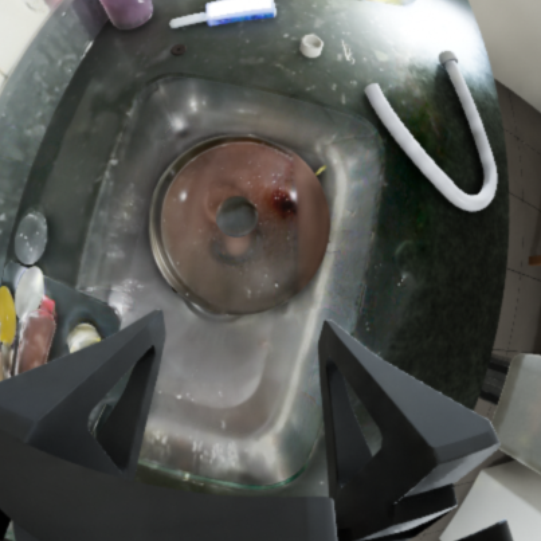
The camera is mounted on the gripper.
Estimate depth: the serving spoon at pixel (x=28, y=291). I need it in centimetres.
22.8 centimetres.
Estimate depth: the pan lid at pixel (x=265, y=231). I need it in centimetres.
33.7 centimetres.
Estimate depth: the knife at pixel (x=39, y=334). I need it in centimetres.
21.2 centimetres.
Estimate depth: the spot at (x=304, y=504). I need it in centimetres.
3.4 centimetres.
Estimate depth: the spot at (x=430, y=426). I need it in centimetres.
4.8 centimetres.
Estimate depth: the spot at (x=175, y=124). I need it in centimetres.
34.0 centimetres.
